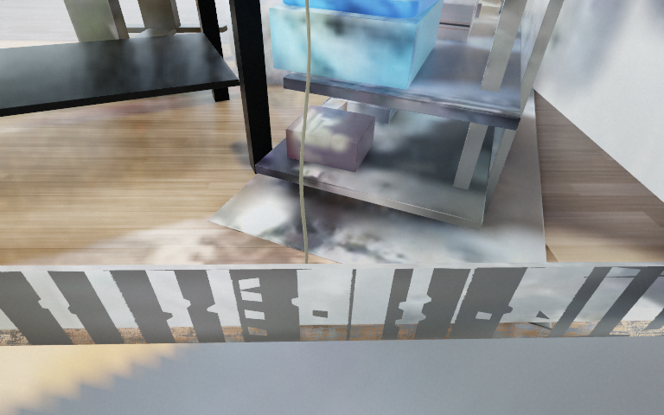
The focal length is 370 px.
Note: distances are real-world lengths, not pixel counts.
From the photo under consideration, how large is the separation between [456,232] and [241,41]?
59.0cm

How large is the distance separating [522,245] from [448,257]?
0.166 m

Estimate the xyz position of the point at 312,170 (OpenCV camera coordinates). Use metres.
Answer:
(-0.041, -0.078, 0.781)

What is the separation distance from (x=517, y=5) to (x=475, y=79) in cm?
13.9

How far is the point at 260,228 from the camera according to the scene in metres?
0.769

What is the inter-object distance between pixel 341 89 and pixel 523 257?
477 millimetres

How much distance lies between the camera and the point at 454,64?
73.0 centimetres

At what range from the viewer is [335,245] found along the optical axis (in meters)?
0.734

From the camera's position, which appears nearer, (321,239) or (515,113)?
(515,113)

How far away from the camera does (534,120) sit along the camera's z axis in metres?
1.226

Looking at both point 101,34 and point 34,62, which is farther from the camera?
point 101,34

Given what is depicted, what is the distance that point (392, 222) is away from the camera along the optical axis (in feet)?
2.608

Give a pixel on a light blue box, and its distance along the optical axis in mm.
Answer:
[375,54], 598 mm

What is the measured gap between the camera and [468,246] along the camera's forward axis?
74.2cm

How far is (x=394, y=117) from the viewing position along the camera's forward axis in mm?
1003

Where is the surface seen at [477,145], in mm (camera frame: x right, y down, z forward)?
(269, -114, 681)

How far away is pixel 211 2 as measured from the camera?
1110 millimetres

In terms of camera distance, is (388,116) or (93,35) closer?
(388,116)
